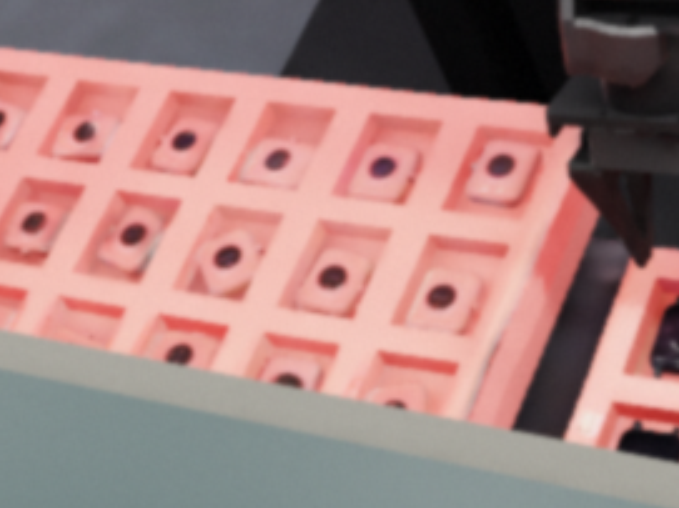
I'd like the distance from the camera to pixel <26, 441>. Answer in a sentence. The z-distance from the camera to pixel <26, 441> is 0.70m.
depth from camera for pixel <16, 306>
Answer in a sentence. The distance between the lens and pixel <16, 306> is 1.32m.
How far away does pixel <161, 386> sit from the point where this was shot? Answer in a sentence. From where the picture was taken, pixel <161, 386> is about 0.70m away.
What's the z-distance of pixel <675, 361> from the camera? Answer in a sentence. The camera is separated from pixel <675, 361> by 1.17m.
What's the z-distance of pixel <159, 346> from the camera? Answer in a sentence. From the lens, pixel <159, 346> is about 1.26m away.
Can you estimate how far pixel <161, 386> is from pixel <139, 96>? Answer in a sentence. Measured in 3D, the distance from pixel <139, 96> to pixel <161, 386> is 0.70m.
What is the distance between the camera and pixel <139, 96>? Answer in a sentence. Pixel <139, 96> sits 1.38m from the camera.
